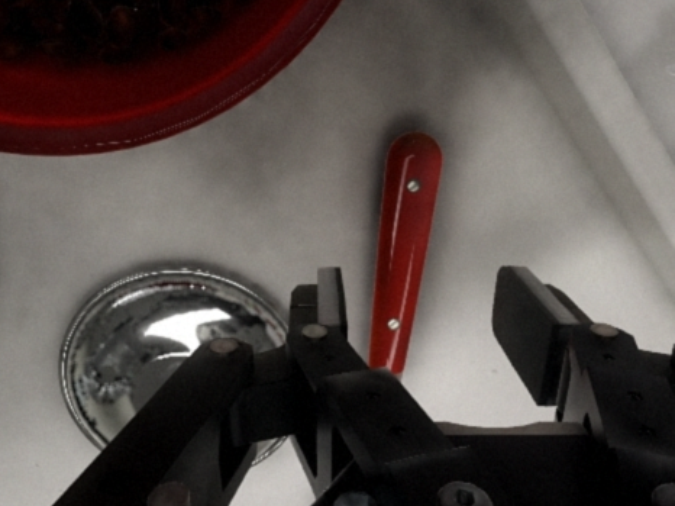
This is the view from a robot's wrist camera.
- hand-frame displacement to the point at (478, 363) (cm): right 3.6 / down 5.0 / forward 4.5
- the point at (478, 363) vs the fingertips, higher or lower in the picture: lower
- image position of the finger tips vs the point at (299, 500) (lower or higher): higher
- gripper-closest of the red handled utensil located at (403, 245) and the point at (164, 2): red handled utensil located at (403, 245)
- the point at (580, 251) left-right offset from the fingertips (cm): right 6.9
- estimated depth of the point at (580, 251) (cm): 21.6
